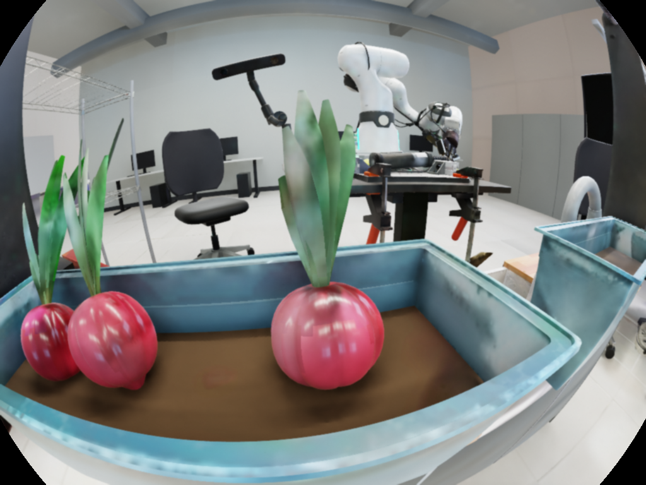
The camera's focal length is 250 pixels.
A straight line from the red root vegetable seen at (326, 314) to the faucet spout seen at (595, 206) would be 15in long.
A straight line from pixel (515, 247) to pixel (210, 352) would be 106in long.
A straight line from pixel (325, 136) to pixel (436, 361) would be 4in long.
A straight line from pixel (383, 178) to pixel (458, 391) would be 18in long.
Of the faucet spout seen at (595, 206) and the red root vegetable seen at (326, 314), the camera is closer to the red root vegetable.
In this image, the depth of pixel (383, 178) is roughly 19in.
